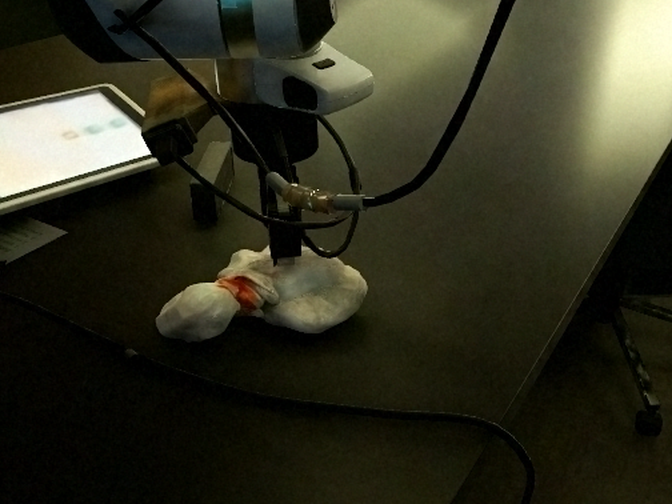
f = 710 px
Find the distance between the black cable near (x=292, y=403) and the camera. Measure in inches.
23.0in

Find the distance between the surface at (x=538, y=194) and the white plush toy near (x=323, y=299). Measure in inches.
16.3in

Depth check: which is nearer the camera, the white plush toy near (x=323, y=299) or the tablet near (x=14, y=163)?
The white plush toy

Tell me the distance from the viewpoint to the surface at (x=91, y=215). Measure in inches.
34.8in

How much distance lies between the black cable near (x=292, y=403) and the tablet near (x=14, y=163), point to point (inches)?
20.0in

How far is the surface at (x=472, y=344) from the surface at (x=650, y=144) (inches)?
24.2in

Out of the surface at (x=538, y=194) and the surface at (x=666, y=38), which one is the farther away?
The surface at (x=666, y=38)

